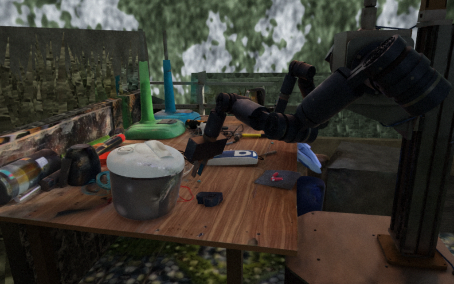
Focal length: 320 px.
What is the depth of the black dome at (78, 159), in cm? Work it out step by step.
Physical size ~ 16.7 cm
Opposite edges: (78, 144), (79, 186)
Apparent size = sqrt((79 - 78)**2 + (186 - 144)**2) = 42 px
Distance = focal length * physical size / apparent size = 320 * 16.7 / 42 = 127.2 cm
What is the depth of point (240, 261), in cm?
107.6
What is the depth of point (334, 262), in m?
1.15
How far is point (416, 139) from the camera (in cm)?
101.8
